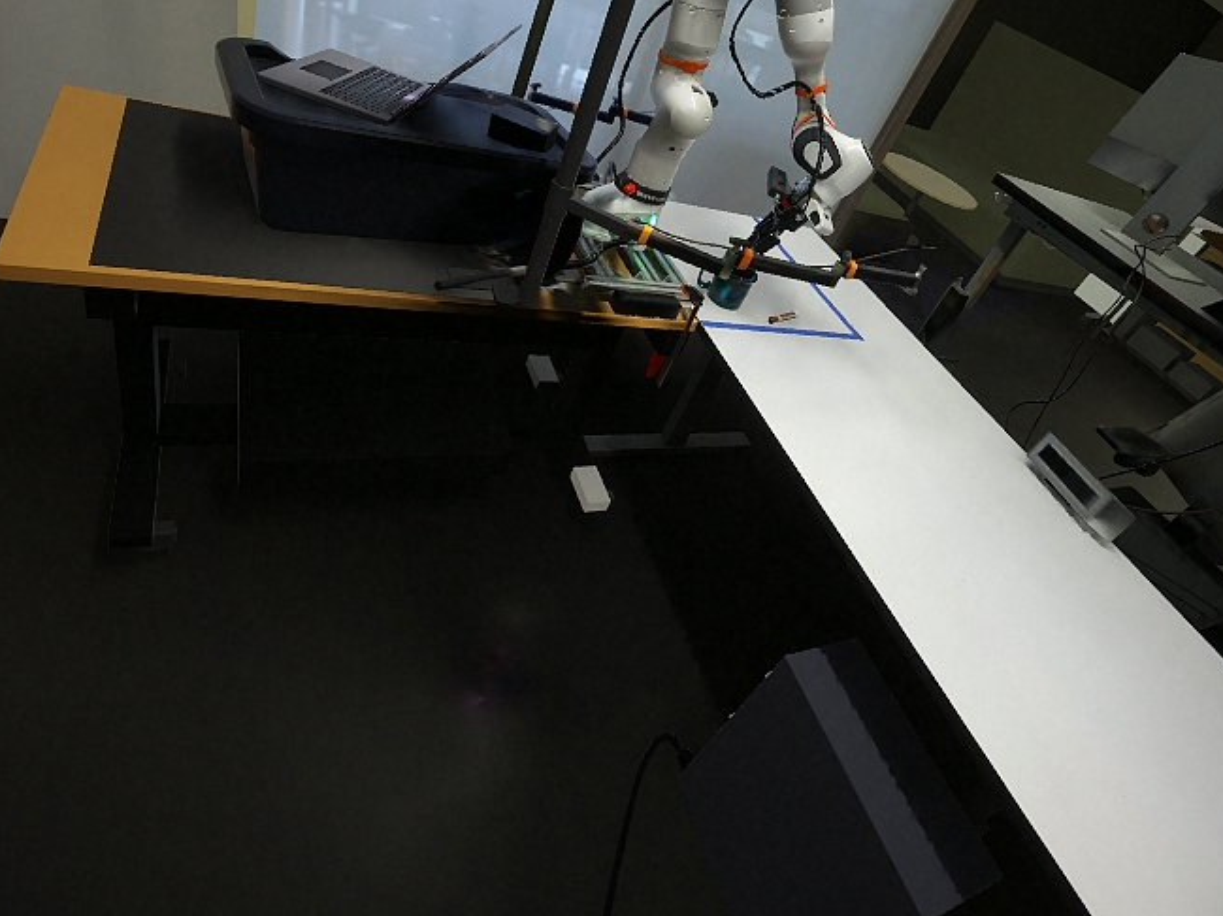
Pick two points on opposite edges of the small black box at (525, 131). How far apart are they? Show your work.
True span ≈ 13.1 cm
Endpoints: (490, 117), (553, 142)
Apparent span = √((553 - 490)² + (142 - 117)²) = 68 px
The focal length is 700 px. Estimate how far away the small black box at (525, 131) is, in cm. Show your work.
Distance from the camera = focal length · true span / apparent span = 700 · 13.1 / 68 = 134.9 cm
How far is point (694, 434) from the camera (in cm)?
248.2
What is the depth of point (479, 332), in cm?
167.9
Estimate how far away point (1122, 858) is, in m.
0.934
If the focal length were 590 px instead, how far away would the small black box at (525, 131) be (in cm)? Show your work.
Distance from the camera = focal length · true span / apparent span = 590 · 13.1 / 68 = 113.7 cm
